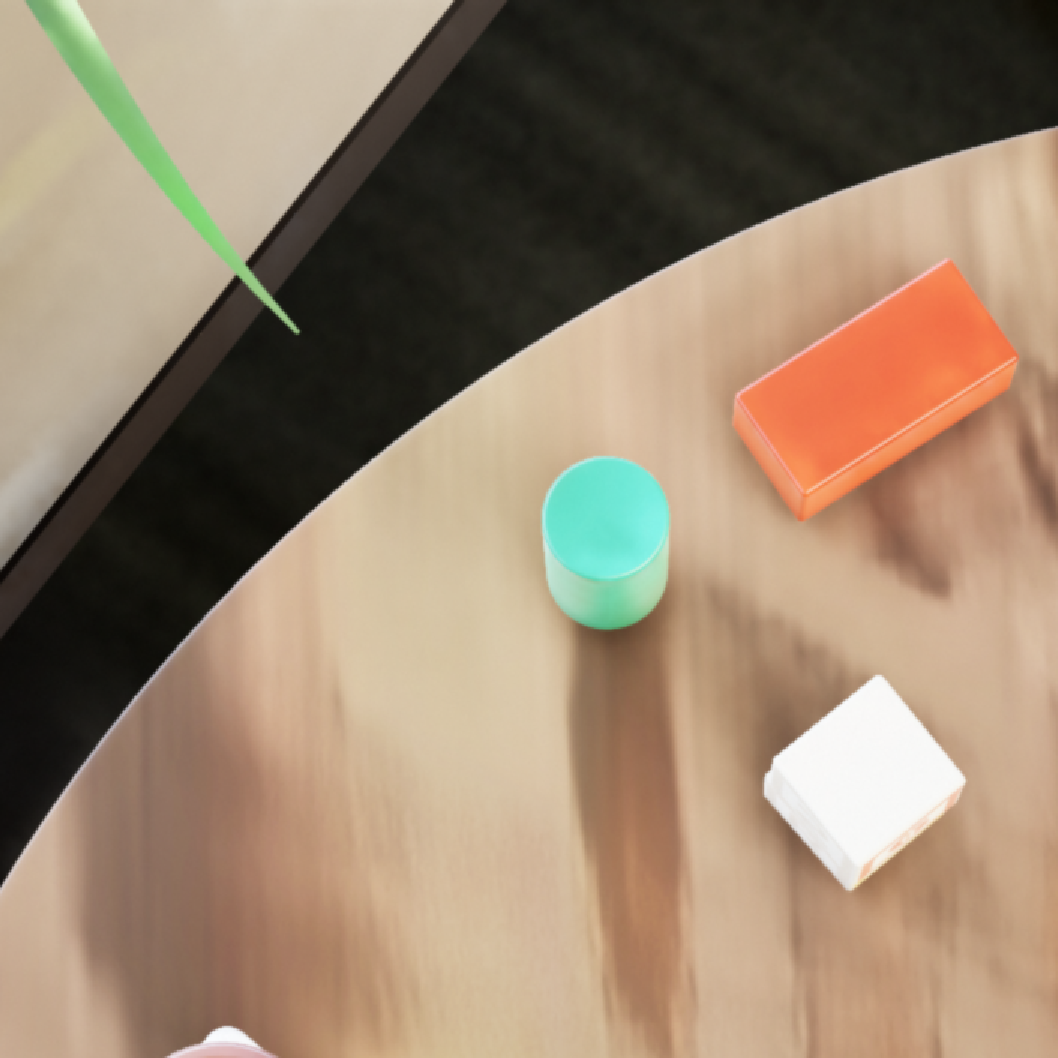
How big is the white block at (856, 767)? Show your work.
True size ≈ 3.5 cm
Edge pixels: (819, 721), (913, 837)
Size in pixels = √((913 - 819)² + (837 - 721)²) = 149 px
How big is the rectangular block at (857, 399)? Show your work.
True size ≈ 6.3 cm
Edge pixels: (759, 464), (990, 314)
Size in pixels = √((990 - 759)² + (464 - 314)²) = 275 px
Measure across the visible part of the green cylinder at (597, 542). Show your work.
True size ≈ 2.8 cm
Edge pixels: (543, 542), (668, 542)
Size in pixels = 668 - 543 = 125 px
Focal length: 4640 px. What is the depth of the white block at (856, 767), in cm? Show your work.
Distance = focal length · true size / size in pixels = 4640 · 3.5 / 149 = 109.0 cm
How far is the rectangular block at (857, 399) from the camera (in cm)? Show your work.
Distance = focal length · true size / size in pixels = 4640 · 6.3 / 275 = 106.3 cm
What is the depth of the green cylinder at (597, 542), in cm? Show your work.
Distance = focal length · true size / size in pixels = 4640 · 2.8 / 125 = 103.9 cm
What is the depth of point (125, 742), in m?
1.077
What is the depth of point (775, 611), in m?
1.077
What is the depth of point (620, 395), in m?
1.088
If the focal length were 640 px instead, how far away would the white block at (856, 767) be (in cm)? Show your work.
Distance = focal length · true size / size in pixels = 640 · 3.5 / 149 = 15.0 cm
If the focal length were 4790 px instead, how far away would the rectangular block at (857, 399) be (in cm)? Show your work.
Distance = focal length · true size / size in pixels = 4790 · 6.3 / 275 = 109.7 cm
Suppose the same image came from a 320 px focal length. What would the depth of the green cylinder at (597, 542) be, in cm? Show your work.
Distance = focal length · true size / size in pixels = 320 · 2.8 / 125 = 7.2 cm
